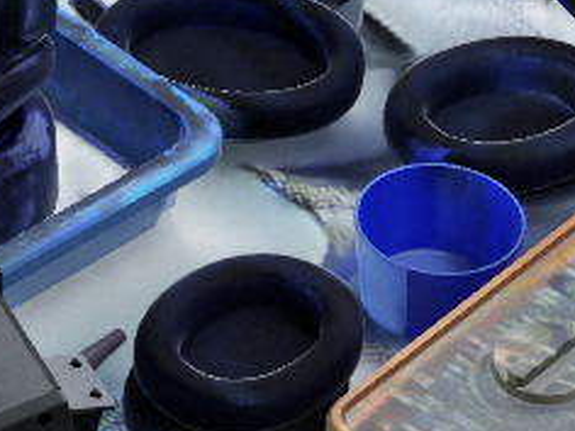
How far does the camera sit from the black headphones at (6, 59), in m?
Answer:
1.80
how far apart the black headphones at (6, 59) and the orange multimeter at (559, 329)
I need it in m.
Answer:
0.23
depth of the orange multimeter at (559, 329)
I need it in m.
Answer:
1.80
What's the distance from my viewpoint to point (568, 230), in m?
Answer:
1.85
Point (322, 332) is how far from the camera, in m?
Answer:
1.82
Can you tell how far point (108, 23) is from the camera, in m?
Answer:
1.95
Give the 3D distance separating point (108, 23) and point (322, 332). I need it in m.
Answer:
0.20
